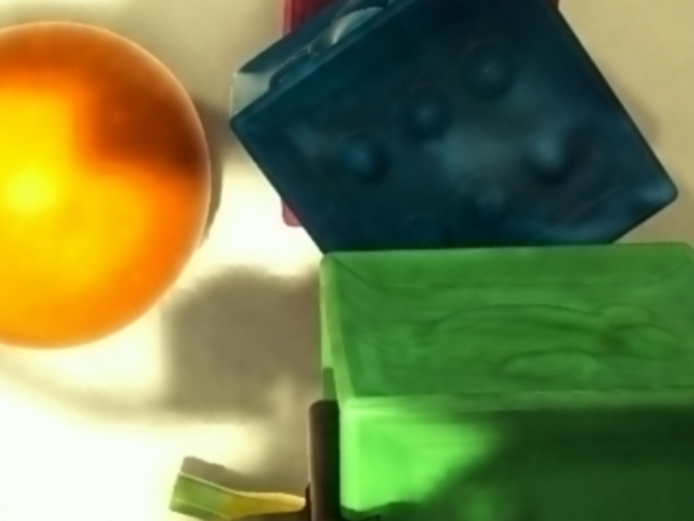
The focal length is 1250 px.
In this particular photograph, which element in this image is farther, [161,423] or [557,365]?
[161,423]

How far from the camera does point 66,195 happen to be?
0.239 m

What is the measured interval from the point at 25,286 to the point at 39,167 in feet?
0.079

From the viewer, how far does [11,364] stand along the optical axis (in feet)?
1.055

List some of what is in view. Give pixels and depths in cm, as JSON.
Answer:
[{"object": "blue cube", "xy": [392, 94], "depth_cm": 20.2}, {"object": "orange fruit", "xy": [50, 139], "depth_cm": 23.9}]

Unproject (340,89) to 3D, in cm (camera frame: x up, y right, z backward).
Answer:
(2.8, -0.1, -20.1)

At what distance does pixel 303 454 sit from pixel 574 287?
17.4cm

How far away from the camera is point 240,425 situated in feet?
1.086

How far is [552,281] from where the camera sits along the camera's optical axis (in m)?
0.176

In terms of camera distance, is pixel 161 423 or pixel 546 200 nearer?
pixel 546 200

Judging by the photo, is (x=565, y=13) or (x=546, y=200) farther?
(x=565, y=13)

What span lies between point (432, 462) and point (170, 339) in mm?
195

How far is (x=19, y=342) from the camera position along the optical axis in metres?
0.260

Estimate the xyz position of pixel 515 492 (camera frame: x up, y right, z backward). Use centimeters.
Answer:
(-2.5, 1.8, -13.7)

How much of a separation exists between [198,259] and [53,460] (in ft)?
0.221

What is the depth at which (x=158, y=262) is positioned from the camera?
0.846ft

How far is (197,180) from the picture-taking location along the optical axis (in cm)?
26.3

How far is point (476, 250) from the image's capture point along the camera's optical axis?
179 mm
